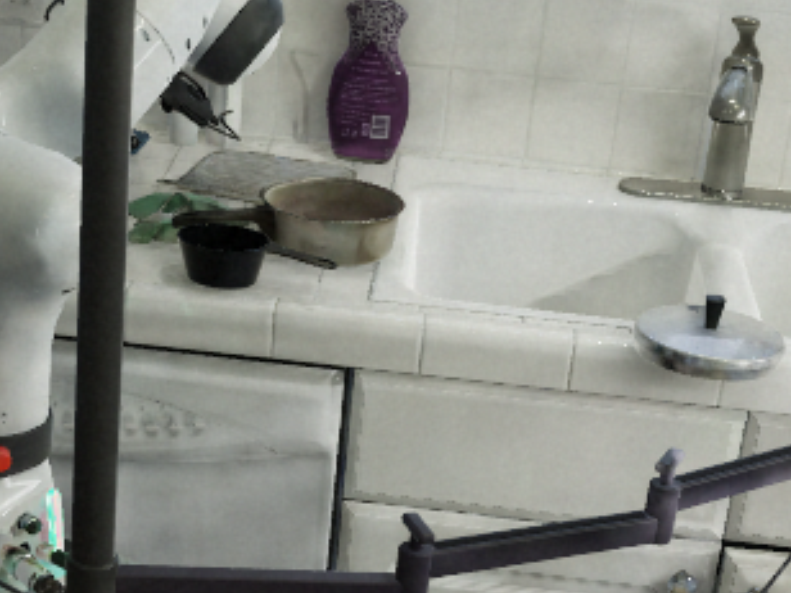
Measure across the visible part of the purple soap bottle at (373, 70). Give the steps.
Physical size ~ 9.1 cm
Edge pixels: (334, 70), (405, 70)
Size in the image = 405 - 334 = 71 px
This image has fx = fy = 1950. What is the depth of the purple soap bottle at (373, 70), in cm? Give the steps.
Distance = focal length * physical size / size in the image = 1950 * 9.1 / 71 = 249.9 cm
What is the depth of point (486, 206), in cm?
248.2
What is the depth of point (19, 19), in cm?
253.4
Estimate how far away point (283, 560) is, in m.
2.16
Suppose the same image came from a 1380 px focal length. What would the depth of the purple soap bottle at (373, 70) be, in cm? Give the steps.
Distance = focal length * physical size / size in the image = 1380 * 9.1 / 71 = 176.9 cm
